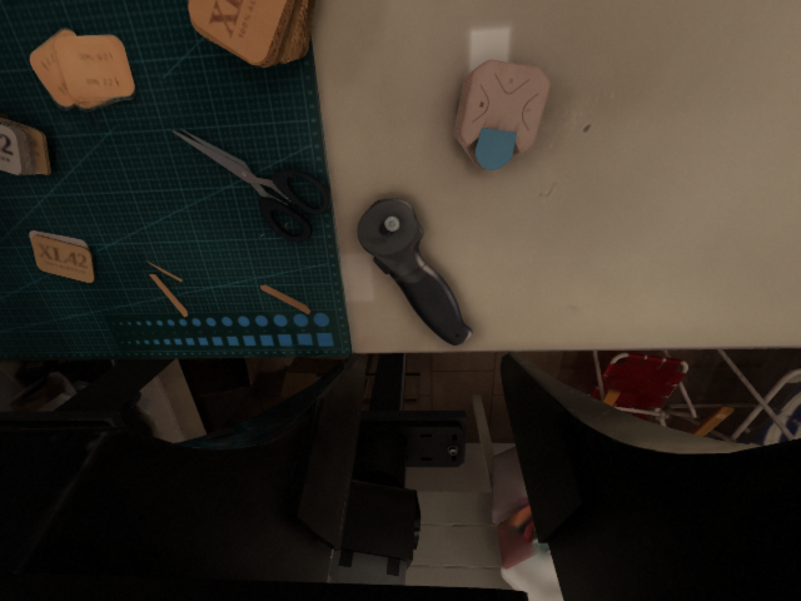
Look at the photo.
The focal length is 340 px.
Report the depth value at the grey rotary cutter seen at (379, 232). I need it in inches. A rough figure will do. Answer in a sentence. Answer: The grey rotary cutter seen at (379, 232) is at a depth of 12 in.
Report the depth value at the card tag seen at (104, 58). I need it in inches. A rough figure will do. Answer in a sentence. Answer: The card tag seen at (104, 58) is at a depth of 11 in.
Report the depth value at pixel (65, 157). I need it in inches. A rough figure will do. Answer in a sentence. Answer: Pixel (65, 157) is at a depth of 12 in.
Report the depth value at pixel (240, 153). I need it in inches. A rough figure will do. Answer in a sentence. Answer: Pixel (240, 153) is at a depth of 12 in.
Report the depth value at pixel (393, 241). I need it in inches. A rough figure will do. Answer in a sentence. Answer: Pixel (393, 241) is at a depth of 12 in.
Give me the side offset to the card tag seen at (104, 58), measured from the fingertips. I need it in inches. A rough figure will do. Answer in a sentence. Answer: I need to move sideways to line up with the card tag seen at (104, 58), and the move is 10 in to the left.
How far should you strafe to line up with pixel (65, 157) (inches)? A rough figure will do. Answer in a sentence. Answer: Compared with the fingertips, pixel (65, 157) sits off to the side by 13 in to the left.
